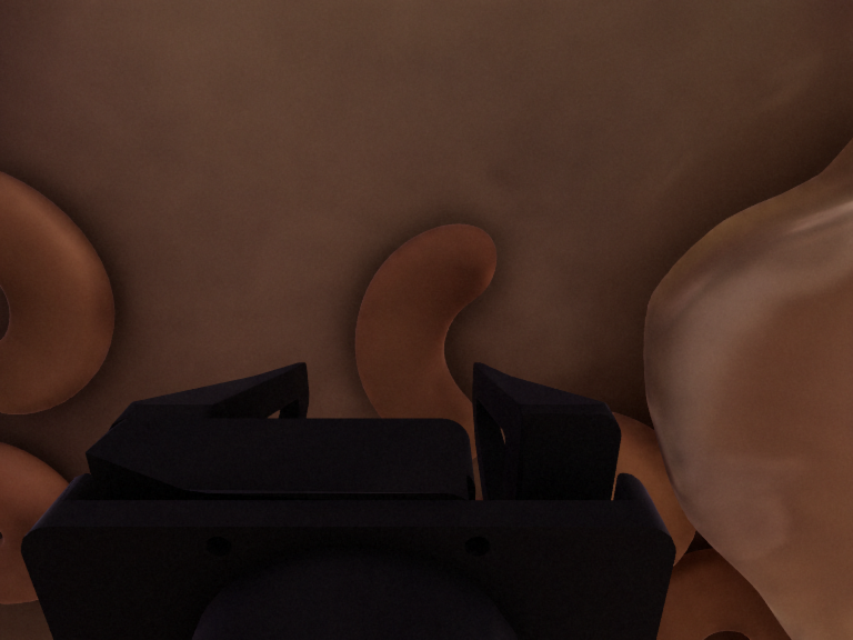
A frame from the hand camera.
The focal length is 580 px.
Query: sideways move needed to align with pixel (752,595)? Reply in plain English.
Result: The left/right gap between the gripper fingers and pixel (752,595) measures 151 mm to the right.
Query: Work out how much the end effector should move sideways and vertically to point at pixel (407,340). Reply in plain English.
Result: Aligning the claw with pixel (407,340) in the end effector's frame takes 5 mm to the right and 10 mm up.
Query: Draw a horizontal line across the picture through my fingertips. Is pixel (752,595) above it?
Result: No.
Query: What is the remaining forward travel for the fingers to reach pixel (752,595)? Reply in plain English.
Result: Looking down the gripper's axis, the fingertips are behind pixel (752,595) by 9 mm.
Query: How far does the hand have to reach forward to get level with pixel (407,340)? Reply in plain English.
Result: The approach depth from the fingertips to pixel (407,340) is about 11 mm.
